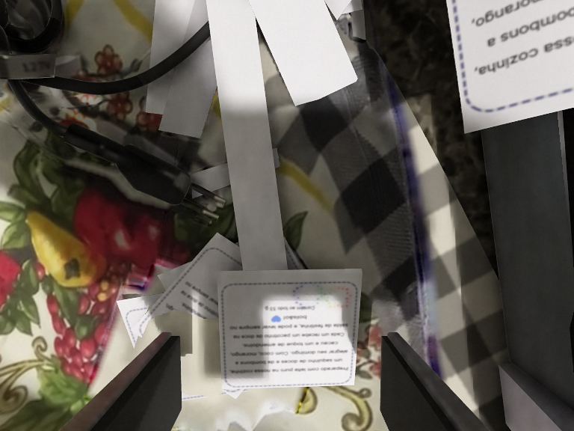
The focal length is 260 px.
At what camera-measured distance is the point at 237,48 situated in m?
0.104

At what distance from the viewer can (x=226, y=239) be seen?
118 millimetres

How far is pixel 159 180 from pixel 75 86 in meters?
0.048

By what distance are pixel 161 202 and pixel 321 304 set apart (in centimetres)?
8.5

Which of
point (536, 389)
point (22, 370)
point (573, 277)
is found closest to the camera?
point (573, 277)

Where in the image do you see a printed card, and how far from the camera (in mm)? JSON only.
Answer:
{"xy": [306, 342], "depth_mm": 118}

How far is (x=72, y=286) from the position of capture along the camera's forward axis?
12.9cm

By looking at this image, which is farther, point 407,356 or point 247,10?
point 247,10

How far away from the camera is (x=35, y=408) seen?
0.430 feet

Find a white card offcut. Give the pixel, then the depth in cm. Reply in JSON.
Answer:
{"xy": [297, 54], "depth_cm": 10.6}

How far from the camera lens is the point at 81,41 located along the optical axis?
0.116 m

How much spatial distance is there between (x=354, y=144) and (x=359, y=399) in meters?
0.119

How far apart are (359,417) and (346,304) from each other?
60mm

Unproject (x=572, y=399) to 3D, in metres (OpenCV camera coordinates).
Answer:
(0.096, 0.062, 0.089)

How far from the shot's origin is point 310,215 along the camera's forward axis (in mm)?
116

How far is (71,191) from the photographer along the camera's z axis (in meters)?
0.115

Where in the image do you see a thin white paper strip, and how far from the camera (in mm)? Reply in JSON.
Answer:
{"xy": [253, 197], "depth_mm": 110}

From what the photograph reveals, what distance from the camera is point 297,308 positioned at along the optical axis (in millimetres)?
116

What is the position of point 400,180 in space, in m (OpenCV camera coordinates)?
(0.047, -0.014, 0.109)

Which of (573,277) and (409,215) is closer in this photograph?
(573,277)
